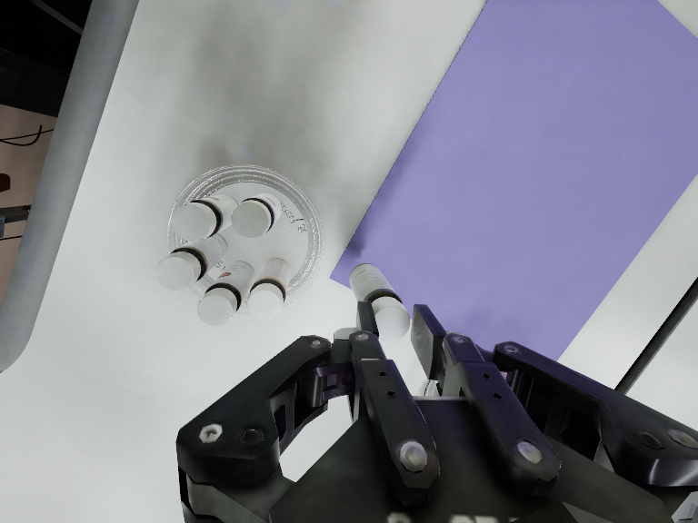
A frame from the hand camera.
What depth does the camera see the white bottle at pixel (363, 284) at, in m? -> Roughly 0.195 meters.
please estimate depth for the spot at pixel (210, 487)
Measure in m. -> Around 0.071 meters.
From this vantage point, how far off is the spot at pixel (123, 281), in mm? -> Its depth is about 259 millimeters.
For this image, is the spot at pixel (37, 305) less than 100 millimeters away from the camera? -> no
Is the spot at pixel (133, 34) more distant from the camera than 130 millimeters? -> yes
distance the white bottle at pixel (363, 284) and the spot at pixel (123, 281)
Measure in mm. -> My estimate is 206 millimeters.
